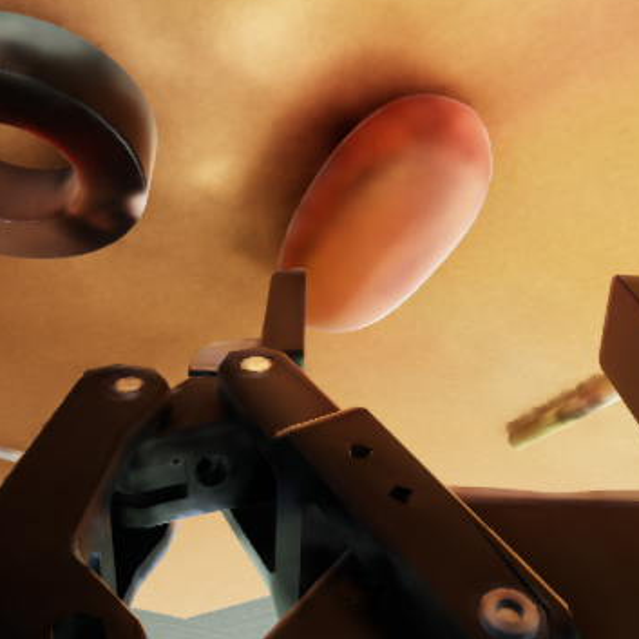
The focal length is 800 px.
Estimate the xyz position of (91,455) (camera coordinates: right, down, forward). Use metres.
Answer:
(-0.028, 0.017, 0.102)

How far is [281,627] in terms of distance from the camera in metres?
0.084

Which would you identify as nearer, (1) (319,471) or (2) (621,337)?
(1) (319,471)

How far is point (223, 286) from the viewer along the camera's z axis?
0.252m

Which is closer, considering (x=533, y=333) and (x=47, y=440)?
(x=47, y=440)

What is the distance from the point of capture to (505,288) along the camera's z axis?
0.823ft

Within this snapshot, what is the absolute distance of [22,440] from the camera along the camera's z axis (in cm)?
35.6

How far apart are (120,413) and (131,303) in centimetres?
15.6

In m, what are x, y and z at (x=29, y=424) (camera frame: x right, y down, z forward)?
(-0.122, 0.043, 0.342)

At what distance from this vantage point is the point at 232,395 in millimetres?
116

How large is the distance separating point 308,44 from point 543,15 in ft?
0.166

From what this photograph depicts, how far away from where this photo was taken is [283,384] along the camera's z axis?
0.117 meters

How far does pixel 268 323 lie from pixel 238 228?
0.092 meters

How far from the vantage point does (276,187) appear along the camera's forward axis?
0.695 feet

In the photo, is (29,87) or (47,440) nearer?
(47,440)

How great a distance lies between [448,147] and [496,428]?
188 mm

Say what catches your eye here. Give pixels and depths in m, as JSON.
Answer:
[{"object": "thin cylindrical stick", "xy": [542, 426], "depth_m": 0.321}, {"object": "reddish-orange oval capsule", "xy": [419, 180], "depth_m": 0.178}]

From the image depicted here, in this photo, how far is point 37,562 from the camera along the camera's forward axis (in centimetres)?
8.6
